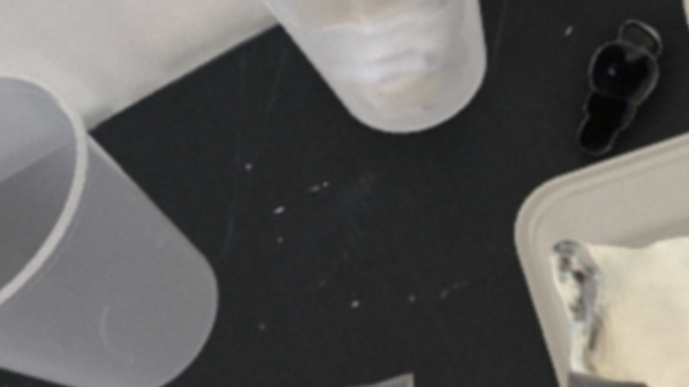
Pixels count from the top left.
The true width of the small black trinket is 22 mm.
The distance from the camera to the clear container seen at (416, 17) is 312 mm.
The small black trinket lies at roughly 354 mm from the camera.
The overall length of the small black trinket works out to 51 mm.
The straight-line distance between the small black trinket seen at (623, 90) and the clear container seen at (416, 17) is 88 mm.
